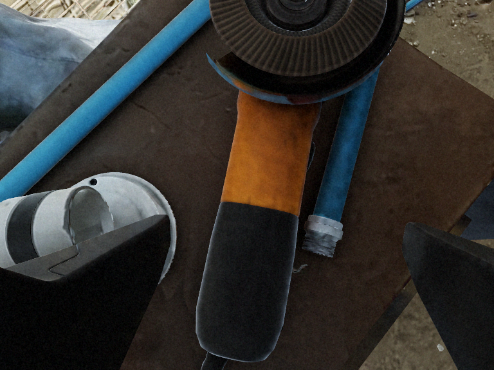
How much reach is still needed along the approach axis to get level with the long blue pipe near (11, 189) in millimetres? 153 mm
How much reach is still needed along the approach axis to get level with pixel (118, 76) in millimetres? 201 mm
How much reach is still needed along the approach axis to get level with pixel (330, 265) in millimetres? 143 mm
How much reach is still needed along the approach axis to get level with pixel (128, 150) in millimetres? 189 mm
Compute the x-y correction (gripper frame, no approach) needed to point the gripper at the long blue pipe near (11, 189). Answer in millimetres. 212 mm left / 44 mm down
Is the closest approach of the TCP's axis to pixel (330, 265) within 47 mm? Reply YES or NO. NO
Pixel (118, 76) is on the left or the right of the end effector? Left
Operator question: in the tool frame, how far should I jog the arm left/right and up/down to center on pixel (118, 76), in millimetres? 133 mm left / 43 mm up
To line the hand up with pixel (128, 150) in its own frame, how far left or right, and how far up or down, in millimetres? 126 mm left / 19 mm down
